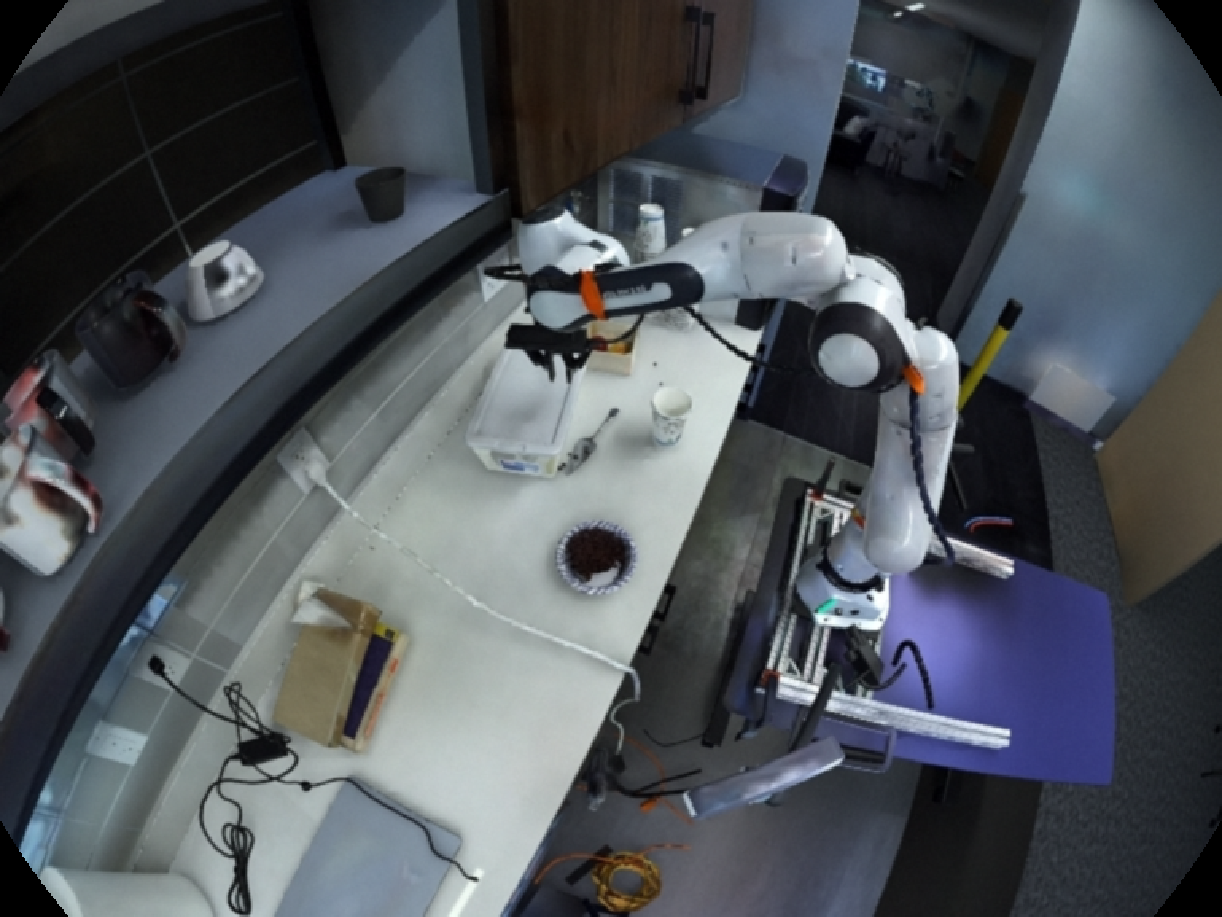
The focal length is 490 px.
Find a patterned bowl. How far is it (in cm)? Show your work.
Location: (607, 583)
Opposite edges: (555, 557), (638, 557)
Apparent span = 638 - 555 = 83 px
Real span: about 15.2 cm
Depth = focal length * real span / apparent span = 490 * 15.2 / 83 = 89.7 cm
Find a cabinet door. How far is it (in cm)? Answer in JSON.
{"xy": [599, 70], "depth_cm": 51.0}
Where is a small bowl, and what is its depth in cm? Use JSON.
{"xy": [207, 292], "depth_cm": 31.0}
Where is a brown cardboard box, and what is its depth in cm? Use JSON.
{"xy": [333, 659], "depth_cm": 69.4}
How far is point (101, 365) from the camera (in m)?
0.237
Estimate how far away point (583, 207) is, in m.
1.346
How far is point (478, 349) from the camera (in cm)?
113.1
